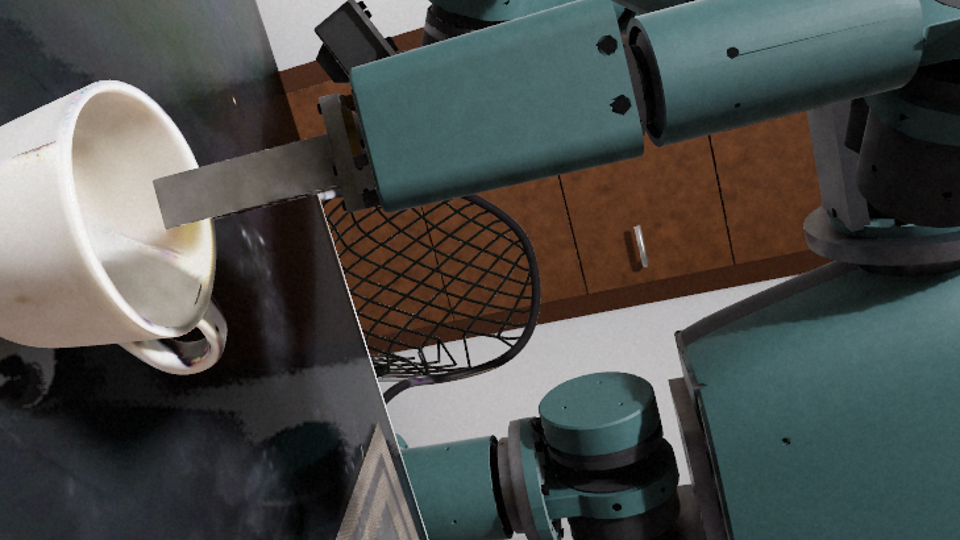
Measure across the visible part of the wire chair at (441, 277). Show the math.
Actual size ≈ 36.5 cm
Endpoints: (364, 302), (533, 249)
Size in the image = sqrt((533 - 364)^2 + (302 - 249)^2) = 177 px
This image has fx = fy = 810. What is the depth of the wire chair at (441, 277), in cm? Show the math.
Depth = focal length * actual size / size in the image = 810 * 36.5 / 177 = 167.0 cm
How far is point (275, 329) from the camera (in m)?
0.499
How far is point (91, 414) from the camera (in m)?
0.320
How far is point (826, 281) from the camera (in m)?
0.687
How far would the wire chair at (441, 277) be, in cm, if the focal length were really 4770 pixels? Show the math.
Depth = focal length * actual size / size in the image = 4770 * 36.5 / 177 = 983.6 cm
